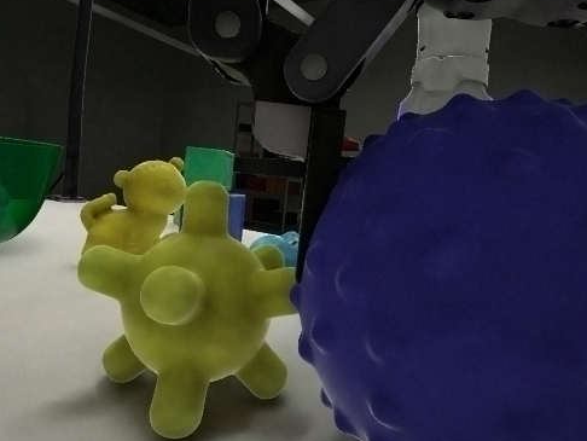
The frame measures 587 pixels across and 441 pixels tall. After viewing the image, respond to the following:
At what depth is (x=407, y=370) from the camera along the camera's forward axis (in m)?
0.060

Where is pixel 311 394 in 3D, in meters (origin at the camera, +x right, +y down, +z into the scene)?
(0.006, 0.061, 0.145)

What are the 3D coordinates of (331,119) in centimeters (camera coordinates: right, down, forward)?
(0.8, -2.0, 8.1)

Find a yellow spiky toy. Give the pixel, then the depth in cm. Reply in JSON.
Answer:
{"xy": [231, 289], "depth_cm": 11.8}

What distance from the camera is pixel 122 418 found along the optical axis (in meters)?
0.119

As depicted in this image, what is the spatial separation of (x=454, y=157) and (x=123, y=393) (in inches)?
4.90

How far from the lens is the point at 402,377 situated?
0.061 meters

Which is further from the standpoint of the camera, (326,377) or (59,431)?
(59,431)

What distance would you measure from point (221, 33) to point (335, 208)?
1.59 inches

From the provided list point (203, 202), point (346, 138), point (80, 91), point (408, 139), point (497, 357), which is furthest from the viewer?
point (80, 91)

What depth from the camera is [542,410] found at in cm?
5.2

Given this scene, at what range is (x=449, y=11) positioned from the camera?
9.3cm

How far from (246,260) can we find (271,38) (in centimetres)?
6.8

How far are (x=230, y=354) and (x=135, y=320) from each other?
0.029 meters

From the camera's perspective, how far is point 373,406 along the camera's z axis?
0.210 feet

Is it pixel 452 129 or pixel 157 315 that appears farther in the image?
pixel 157 315

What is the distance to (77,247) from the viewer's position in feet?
1.154

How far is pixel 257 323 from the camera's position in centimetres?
12.3
